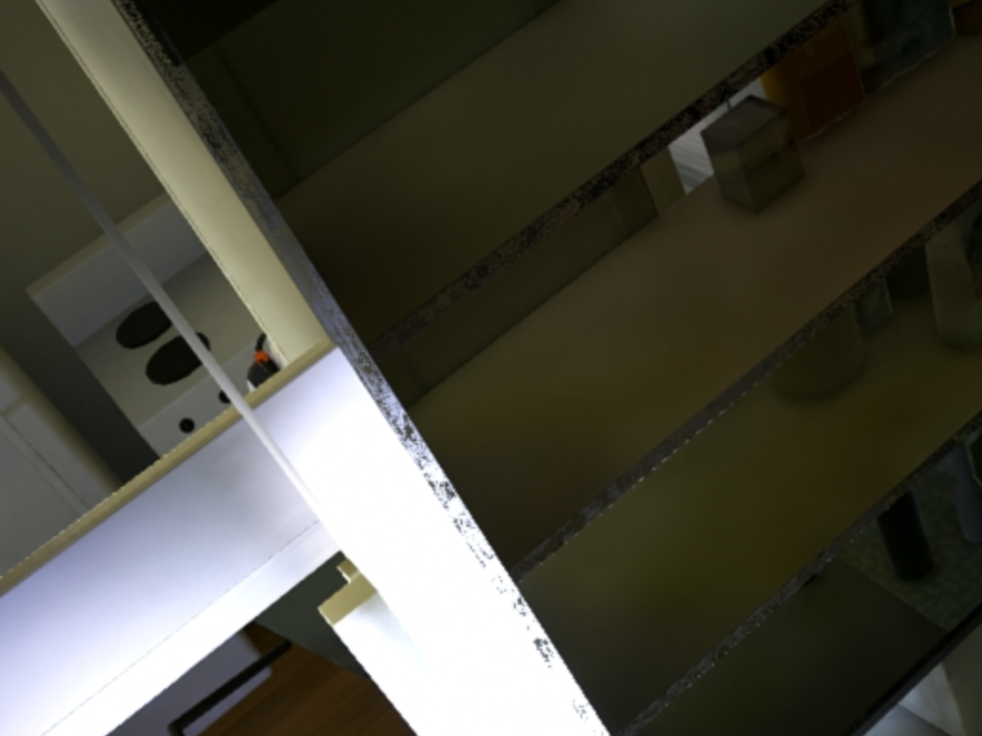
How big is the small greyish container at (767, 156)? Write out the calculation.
Physical size ≈ 11.6 cm
Edge pixels: (736, 102), (771, 203)
Apparent size = √((771 − 736)² + (203 − 102)²) = 107 px
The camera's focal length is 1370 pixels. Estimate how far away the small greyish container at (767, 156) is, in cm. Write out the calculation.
Distance = focal length × physical size ÷ apparent size = 1370 × 11.6 ÷ 107 = 148.5 cm
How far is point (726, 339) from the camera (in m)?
1.387
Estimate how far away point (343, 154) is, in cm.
132.0
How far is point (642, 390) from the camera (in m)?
1.377
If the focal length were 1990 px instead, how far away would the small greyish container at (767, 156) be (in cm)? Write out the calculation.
Distance = focal length × physical size ÷ apparent size = 1990 × 11.6 ÷ 107 = 215.7 cm
